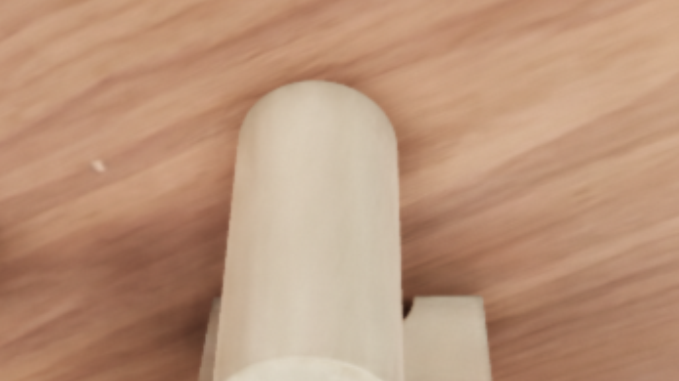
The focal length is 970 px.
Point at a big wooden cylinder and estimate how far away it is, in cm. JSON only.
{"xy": [325, 335], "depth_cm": 14.6}
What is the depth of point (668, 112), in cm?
18.5
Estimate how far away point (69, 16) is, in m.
0.170
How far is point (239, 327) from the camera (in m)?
0.151
